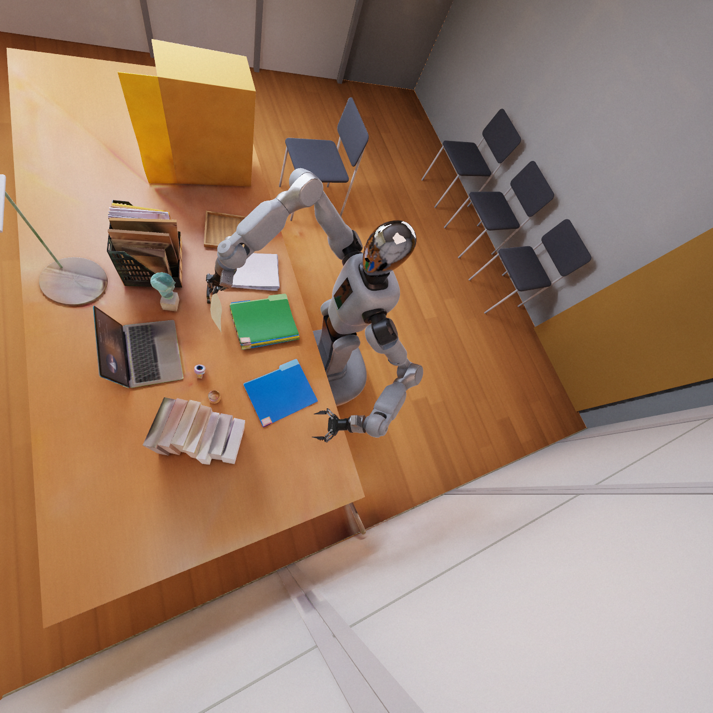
true width of the green folder near (264,317)	0.3 metres
the blue folder near (280,392) - width	0.3 metres
measured depth of the green folder near (264,317)	1.8 metres
